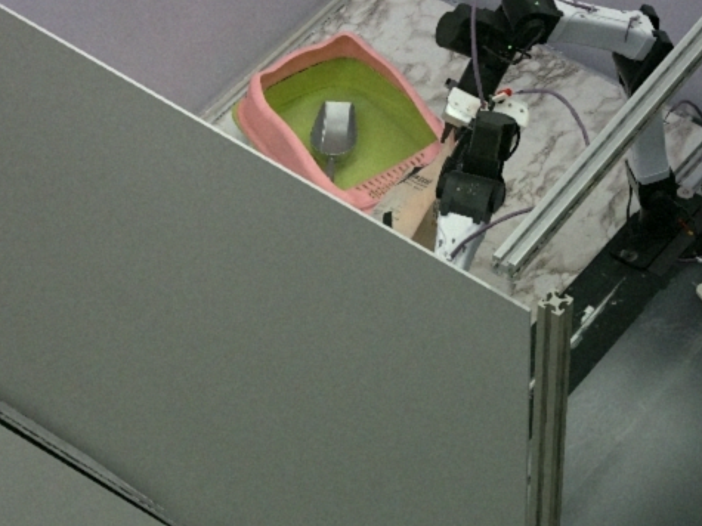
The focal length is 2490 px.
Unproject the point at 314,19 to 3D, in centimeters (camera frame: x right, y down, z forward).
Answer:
(-6.7, -44.3, 454.4)

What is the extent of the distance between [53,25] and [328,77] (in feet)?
2.09

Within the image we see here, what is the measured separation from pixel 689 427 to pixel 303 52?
36.87 inches

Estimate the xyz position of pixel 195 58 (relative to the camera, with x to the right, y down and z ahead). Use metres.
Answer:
(-0.267, -0.352, 4.287)

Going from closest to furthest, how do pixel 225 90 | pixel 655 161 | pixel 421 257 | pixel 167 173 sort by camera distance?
pixel 421 257
pixel 167 173
pixel 655 161
pixel 225 90

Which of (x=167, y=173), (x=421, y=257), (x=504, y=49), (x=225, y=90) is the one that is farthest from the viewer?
(x=225, y=90)

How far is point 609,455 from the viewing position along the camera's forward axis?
151.62 inches

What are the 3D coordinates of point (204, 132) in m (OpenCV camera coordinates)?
(-0.179, -0.160, 3.042)

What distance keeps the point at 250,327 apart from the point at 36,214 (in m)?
0.40

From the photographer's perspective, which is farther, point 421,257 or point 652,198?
point 652,198

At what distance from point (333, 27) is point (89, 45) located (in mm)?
647

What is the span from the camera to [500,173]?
353.2 centimetres

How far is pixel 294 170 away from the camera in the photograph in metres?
4.13

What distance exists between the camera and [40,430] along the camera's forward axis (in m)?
3.95

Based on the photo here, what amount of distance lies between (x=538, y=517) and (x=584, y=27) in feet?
3.08

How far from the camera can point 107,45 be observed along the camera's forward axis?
4042 millimetres

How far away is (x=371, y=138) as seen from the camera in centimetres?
431.6

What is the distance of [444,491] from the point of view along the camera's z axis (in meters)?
3.25

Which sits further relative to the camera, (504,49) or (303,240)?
(504,49)

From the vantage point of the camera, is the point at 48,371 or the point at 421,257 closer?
the point at 421,257

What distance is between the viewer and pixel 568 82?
441.3 cm

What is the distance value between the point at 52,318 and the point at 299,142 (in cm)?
63.4

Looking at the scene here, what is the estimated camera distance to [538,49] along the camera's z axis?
447.0cm
